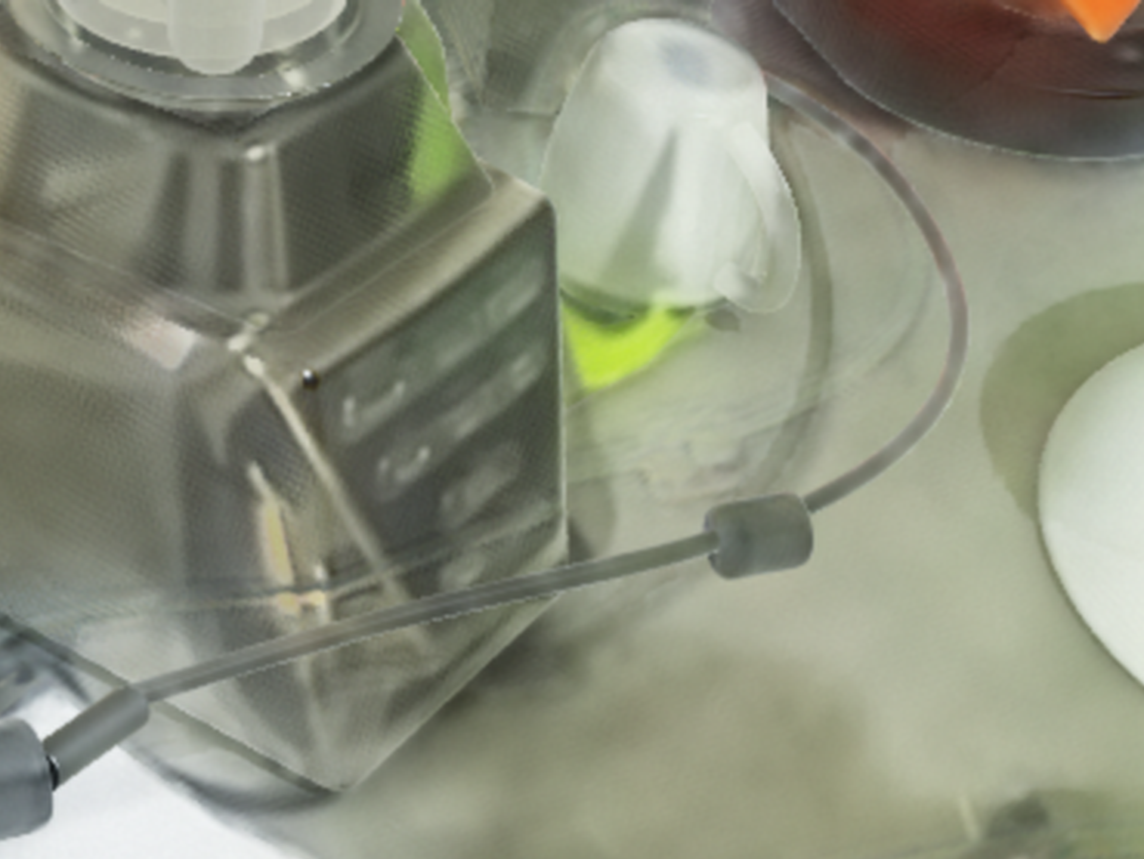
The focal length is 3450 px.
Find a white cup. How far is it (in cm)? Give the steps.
Position in the image: (678, 146)
Edges: (660, 19), (673, 308)
Apparent span = sqrt((673 - 660)**2 + (308 - 19)**2) = 289 px
Actual span ~ 8.9 cm
Distance = focal length * actual span / apparent span = 3450 * 8.9 / 289 = 106.2 cm
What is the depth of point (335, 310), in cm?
86.4
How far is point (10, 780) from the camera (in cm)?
75.4
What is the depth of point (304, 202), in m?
0.85
